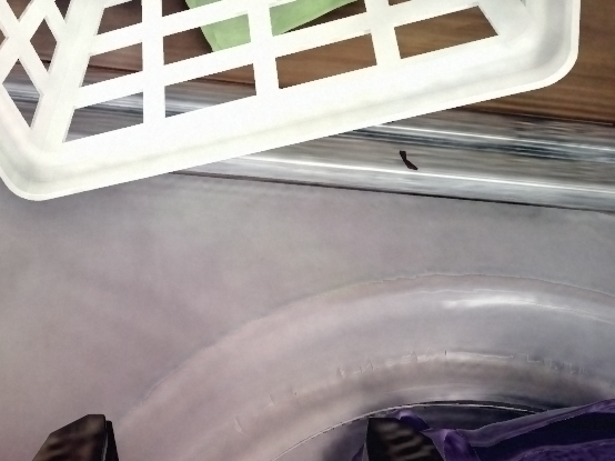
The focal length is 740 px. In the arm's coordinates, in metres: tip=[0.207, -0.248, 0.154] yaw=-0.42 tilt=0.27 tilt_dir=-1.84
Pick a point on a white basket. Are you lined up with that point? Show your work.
White basket: pixel (33, 166)
Going straight down, the gripper lands at: (234, 26)
Gap right in the image ≈ -0.056 m
Gap up in the image ≈ -0.009 m
Image right, in the arm's axes = (cos(yaw), sin(yaw)) = (cos(-0.42), sin(-0.42)) = (0.913, -0.408)
Image up, in the arm's axes = (-sin(yaw), cos(yaw)) = (0.408, 0.913)
Move = gap right × image right + gap up × image up = -0.056 × (0.913, -0.408) + (-0.009) × (0.408, 0.913) = (-0.055, 0.015) m
Target = tip + move = (0.207, -0.248) + (-0.055, 0.015) = (0.152, -0.233) m
Distance to move = √((-0.055)² + 0.015²) = 0.057 m
Lined up (within 0.02 m)? 0.057 ≥ 0.02, so no
